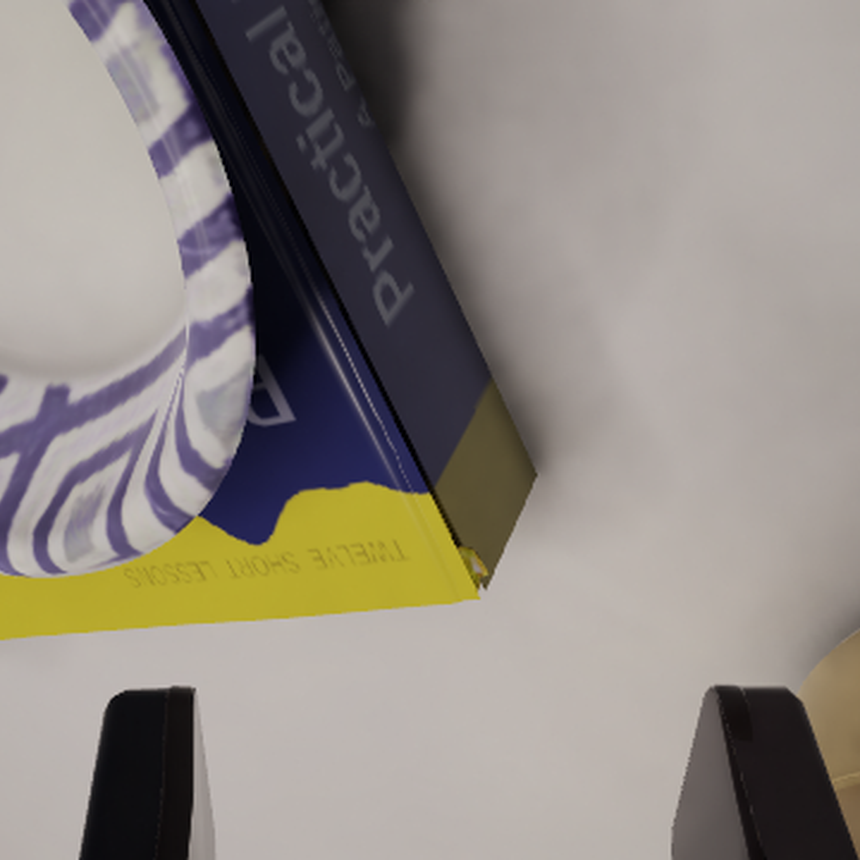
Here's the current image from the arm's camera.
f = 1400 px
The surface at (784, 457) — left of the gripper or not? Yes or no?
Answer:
No.
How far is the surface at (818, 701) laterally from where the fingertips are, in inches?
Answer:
right: 3.1
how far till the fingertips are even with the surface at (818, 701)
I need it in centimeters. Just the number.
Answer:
10.4
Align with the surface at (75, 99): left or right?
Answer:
left
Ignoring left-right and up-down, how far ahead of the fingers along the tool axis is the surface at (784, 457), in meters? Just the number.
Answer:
0.134
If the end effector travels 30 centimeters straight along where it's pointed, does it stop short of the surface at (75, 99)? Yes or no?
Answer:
No.
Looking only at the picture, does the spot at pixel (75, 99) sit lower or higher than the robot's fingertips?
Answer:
Higher.
